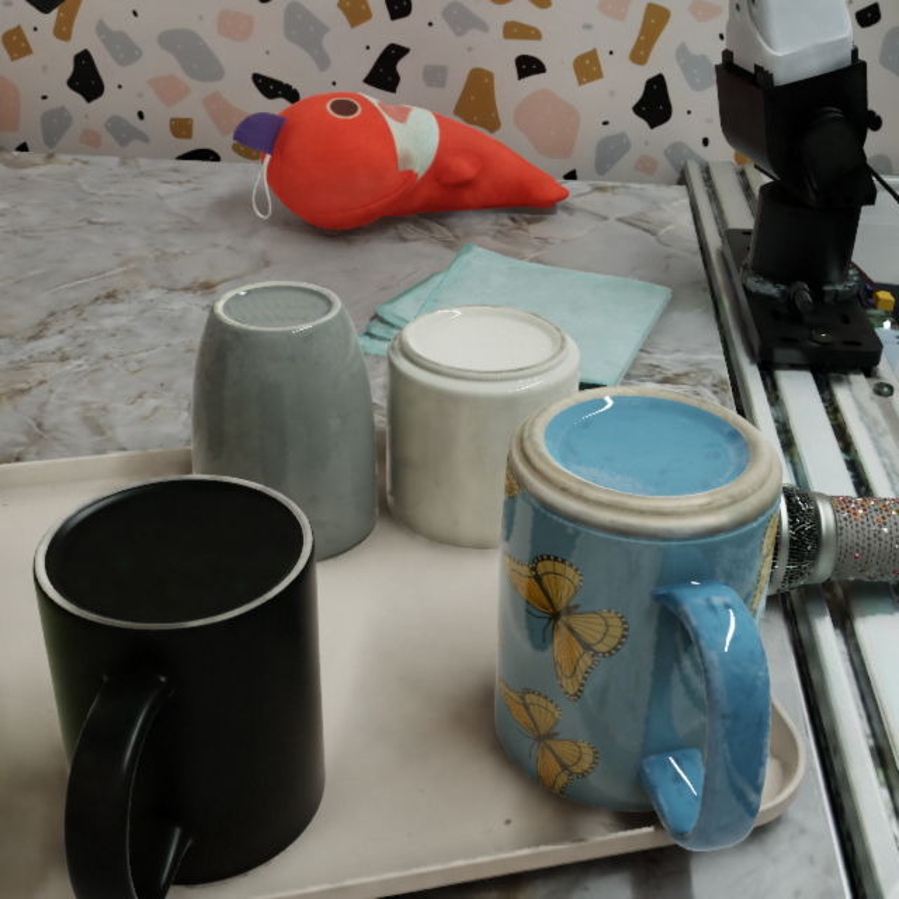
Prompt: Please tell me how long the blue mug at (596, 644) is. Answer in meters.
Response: 0.138 metres.

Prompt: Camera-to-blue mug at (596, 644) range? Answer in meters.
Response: 0.360 metres.

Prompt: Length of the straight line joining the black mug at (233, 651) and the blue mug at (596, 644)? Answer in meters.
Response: 0.108 metres.

